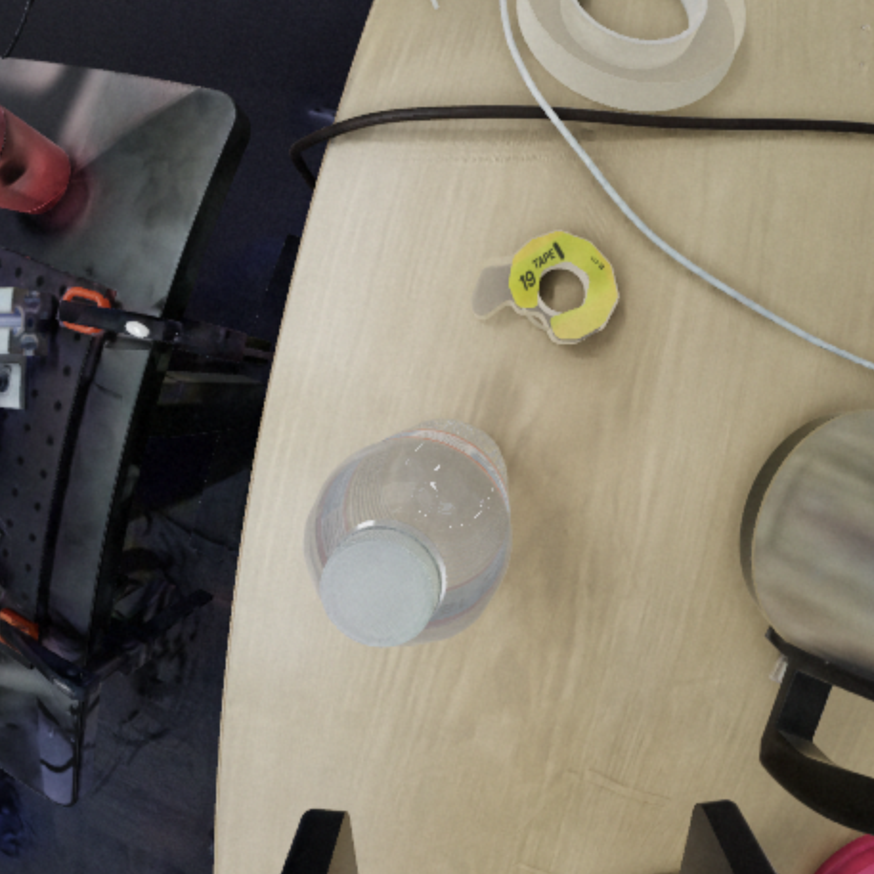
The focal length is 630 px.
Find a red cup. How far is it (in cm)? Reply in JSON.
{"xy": [10, 169], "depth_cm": 30.9}
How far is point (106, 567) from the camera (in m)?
0.393
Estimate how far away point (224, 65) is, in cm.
116.0
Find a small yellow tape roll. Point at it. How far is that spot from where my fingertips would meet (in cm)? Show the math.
Where the fingertips would meet: pixel (520, 839), depth: about 9.1 cm
Small yellow tape roll: pixel (503, 282), depth: about 31.1 cm
Forward = object depth - fingertip depth = 31.1 - 9.1 = 22.0 cm
Right of the fingertips: about 0.4 cm
Down from the fingertips: about -13.3 cm
Total distance = sqrt(forward^2 + right^2 + down^2) = sqrt(22.0^2 + 0.4^2 + (-13.3)^2) = 25.7 cm
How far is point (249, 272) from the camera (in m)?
1.164
